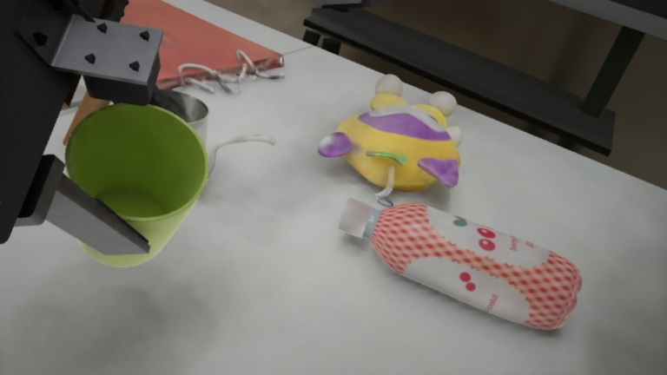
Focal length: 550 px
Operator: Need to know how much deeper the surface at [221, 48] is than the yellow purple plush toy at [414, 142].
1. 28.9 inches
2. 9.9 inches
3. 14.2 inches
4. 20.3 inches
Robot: 2. 9.9 inches
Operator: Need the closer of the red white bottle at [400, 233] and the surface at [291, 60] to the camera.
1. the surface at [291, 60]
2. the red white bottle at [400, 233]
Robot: 2. the red white bottle at [400, 233]
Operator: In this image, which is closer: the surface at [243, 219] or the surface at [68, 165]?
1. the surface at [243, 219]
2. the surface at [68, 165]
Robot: 2. the surface at [68, 165]
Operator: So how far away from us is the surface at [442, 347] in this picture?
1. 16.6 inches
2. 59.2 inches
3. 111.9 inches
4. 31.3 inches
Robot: 1. 16.6 inches
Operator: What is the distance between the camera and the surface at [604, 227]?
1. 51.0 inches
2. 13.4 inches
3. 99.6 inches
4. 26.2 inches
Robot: 4. 26.2 inches
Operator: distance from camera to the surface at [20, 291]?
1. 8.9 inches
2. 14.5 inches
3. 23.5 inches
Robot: 2. 14.5 inches
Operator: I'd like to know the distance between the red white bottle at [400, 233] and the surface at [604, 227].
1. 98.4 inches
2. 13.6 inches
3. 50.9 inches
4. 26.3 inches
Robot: 2. 13.6 inches
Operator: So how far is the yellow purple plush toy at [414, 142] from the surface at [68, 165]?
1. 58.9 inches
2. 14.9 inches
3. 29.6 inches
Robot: 2. 14.9 inches
